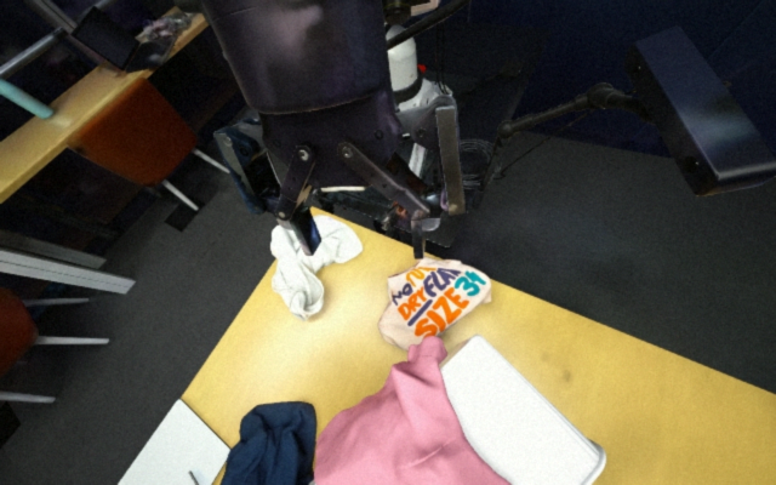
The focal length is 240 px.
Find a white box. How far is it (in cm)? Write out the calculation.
Location: (534, 427)
Edges: (482, 459), (541, 395)
Apparent size = √((541 - 482)² + (459 - 395)²) = 87 px
Real size ≈ 9.6 cm
Distance = focal length × real size / apparent size = 240 × 9.6 / 87 = 26.5 cm
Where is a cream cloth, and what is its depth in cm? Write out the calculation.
Location: (460, 290)
Edges: (378, 326), (477, 270)
Apparent size = √((477 - 378)² + (326 - 270)²) = 114 px
Real size ≈ 26.4 cm
Distance = focal length × real size / apparent size = 240 × 26.4 / 114 = 55.6 cm
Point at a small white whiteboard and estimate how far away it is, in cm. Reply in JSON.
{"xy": [187, 452], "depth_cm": 55.1}
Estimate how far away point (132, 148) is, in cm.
135.7
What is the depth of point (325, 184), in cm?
15.5
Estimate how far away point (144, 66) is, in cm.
132.9
